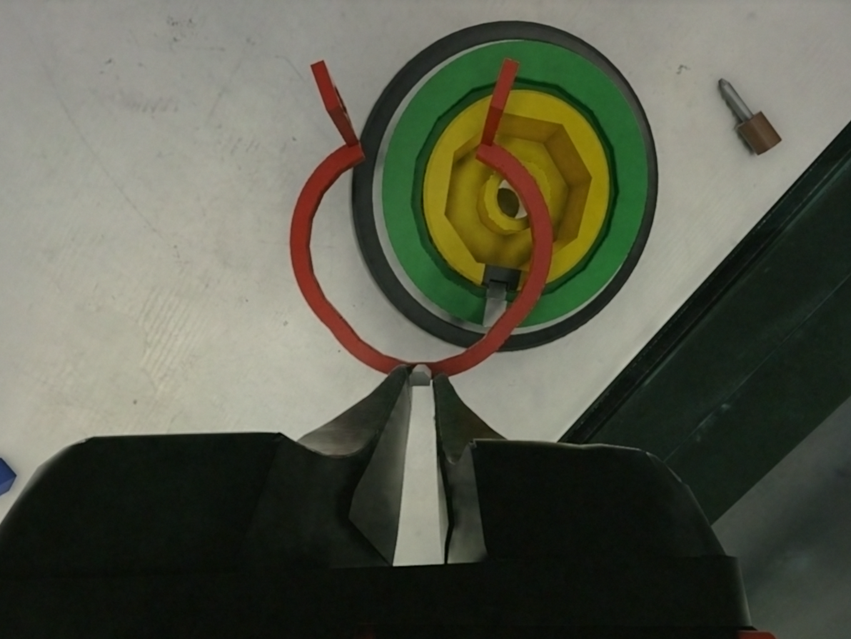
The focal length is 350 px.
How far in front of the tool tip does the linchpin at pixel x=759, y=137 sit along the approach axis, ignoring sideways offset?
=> 14.6 cm
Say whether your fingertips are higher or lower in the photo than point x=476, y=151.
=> lower
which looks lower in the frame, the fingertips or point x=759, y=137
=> the fingertips
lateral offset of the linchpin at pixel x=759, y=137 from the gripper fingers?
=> 20.1 cm right
